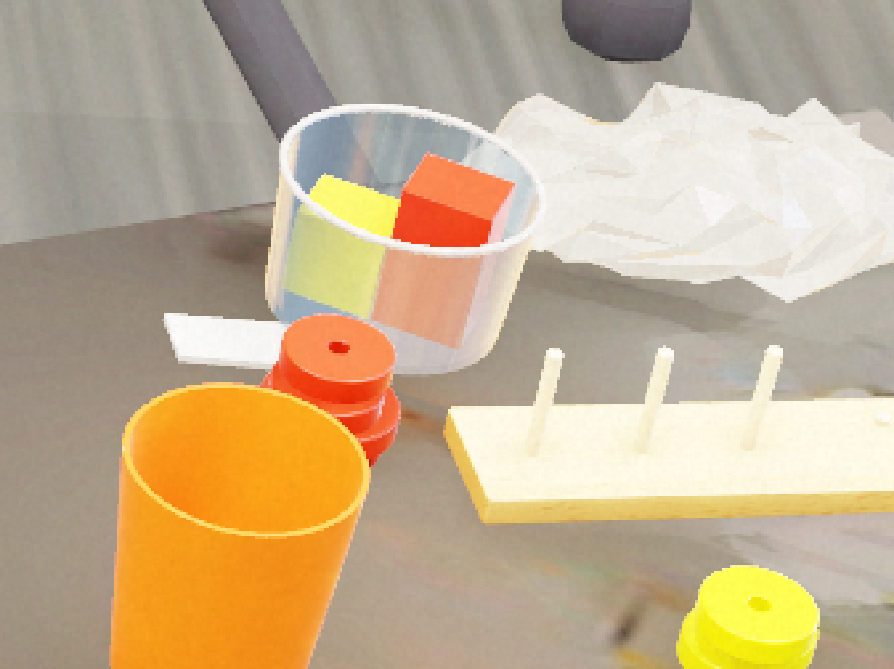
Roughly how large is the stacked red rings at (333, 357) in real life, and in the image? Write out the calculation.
True size ≈ 3.8 cm
Edge pixels: (281, 347), (392, 369)
Size in the image = √((392 - 281)² + (369 - 347)²) = 113 px
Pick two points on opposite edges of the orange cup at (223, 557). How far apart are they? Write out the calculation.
True size ≈ 7.0 cm
Edge pixels: (119, 522), (333, 594)
Size in the image = √((333 - 119)² + (594 - 522)²) = 226 px
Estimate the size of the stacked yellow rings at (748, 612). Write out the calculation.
True size ≈ 3.9 cm
Edge pixels: (698, 596), (814, 634)
Size in the image = √((814 - 698)² + (634 - 596)²) = 122 px
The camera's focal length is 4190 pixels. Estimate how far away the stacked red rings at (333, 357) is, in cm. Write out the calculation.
Distance from the camera = focal length × true size / size in the image = 4190 × 3.8 / 113 = 140.9 cm
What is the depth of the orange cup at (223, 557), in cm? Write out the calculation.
Distance from the camera = focal length × true size / size in the image = 4190 × 7.0 / 226 = 129.8 cm
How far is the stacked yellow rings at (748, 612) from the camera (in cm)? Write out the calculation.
Distance from the camera = focal length × true size / size in the image = 4190 × 3.9 / 122 = 133.9 cm
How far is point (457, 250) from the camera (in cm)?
144.4
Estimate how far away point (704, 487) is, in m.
1.44
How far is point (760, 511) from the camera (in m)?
1.45
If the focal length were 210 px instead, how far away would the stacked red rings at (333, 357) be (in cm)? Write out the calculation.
Distance from the camera = focal length × true size / size in the image = 210 × 3.8 / 113 = 7.1 cm
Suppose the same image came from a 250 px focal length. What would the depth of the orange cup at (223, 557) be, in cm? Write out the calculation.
Distance from the camera = focal length × true size / size in the image = 250 × 7.0 / 226 = 7.7 cm
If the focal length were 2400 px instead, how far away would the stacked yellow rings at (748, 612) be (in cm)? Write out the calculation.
Distance from the camera = focal length × true size / size in the image = 2400 × 3.9 / 122 = 76.7 cm
